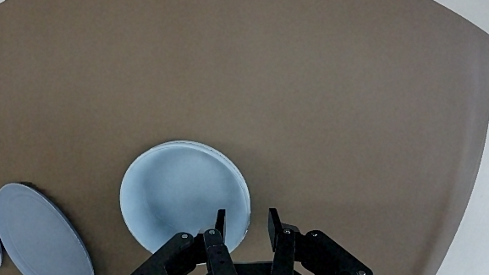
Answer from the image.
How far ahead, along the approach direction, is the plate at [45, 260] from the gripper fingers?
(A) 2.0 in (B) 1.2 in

A

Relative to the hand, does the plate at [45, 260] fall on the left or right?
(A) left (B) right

A

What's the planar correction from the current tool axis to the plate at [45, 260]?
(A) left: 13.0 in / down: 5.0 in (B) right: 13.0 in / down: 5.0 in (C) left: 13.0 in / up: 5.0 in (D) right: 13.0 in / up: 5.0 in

A

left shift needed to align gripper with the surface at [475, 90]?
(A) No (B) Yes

A

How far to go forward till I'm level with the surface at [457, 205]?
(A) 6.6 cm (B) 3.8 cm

B

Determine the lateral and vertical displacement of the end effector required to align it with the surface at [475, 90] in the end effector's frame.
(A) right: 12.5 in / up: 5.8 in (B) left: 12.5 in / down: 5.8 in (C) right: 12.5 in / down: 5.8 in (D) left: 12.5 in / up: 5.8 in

A

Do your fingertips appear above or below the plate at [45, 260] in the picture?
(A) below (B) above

B

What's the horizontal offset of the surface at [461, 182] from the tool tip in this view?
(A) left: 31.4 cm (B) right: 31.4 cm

B

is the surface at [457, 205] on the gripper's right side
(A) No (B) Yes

B

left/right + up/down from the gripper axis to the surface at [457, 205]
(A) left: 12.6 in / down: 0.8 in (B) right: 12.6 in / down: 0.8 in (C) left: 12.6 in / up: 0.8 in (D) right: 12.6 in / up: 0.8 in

B

